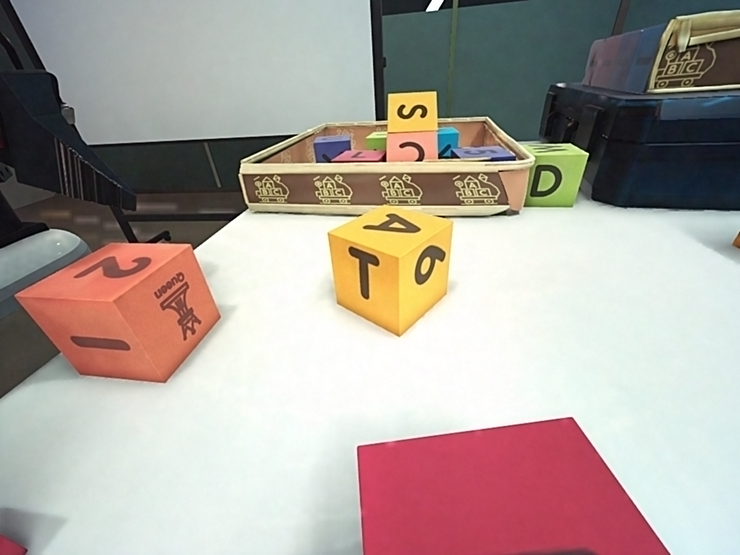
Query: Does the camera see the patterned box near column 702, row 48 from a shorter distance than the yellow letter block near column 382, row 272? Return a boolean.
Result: false
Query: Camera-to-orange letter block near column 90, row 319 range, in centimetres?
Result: 13.1 cm
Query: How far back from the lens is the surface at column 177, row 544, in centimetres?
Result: 9.6 cm
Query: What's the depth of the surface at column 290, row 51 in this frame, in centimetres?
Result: 124.8 cm
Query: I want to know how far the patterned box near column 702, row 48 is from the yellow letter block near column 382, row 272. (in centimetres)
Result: 34.2 cm
